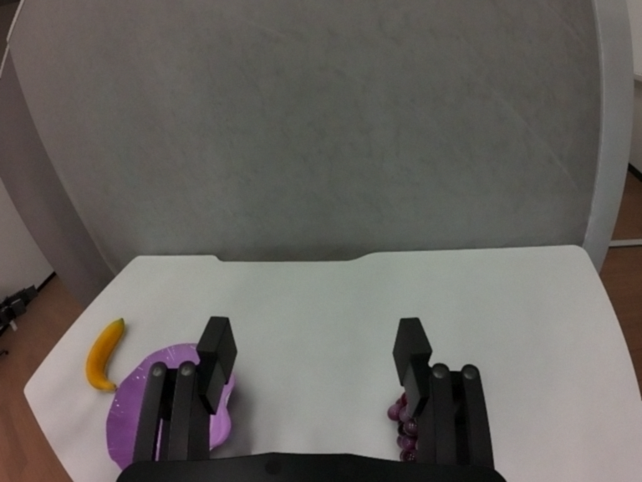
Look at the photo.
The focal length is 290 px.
Prompt: gripper to the point at x=254, y=384 move?? left right up down fwd back
A: left 89 mm, down 260 mm and forward 159 mm
B: right 89 mm, down 260 mm and forward 159 mm
C: left 89 mm, up 260 mm and forward 159 mm
D: right 89 mm, up 260 mm and forward 159 mm
Response: A

Prompt: Based on the wrist camera, what up or down move of the end effector aligns it with the point at x=314, y=103?
A: down 82 mm
B: up 82 mm
Response: B

Prompt: Looking at the image, is the point at x=354, y=308 situated on the gripper's left or right?
A: right
B: left
Response: A

Prompt: how far forward along the tool axis is the point at x=314, y=103 relative to the finger tips
A: 176 mm
B: 382 mm
Response: B

Prompt: Along the approach vector, what's the offset from the TCP to the point at x=354, y=308?
A: 454 mm
B: 776 mm
C: 266 mm
Response: C

